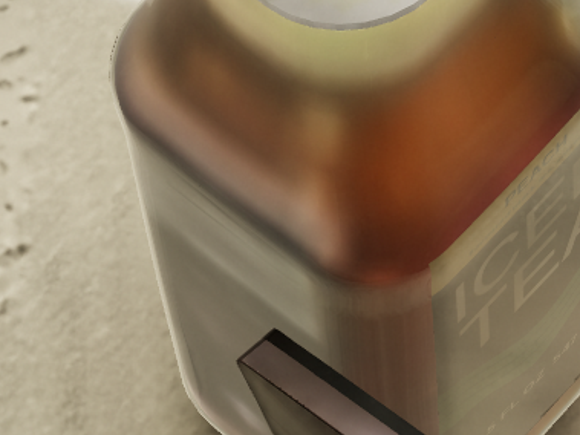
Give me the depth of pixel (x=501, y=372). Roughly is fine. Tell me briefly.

22 inches, roughly.

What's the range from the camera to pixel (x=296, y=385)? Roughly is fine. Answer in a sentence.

That's 19 inches.

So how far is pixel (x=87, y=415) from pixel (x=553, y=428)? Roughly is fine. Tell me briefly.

approx 3 inches

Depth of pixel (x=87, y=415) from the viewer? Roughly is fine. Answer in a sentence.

That's 25 inches.

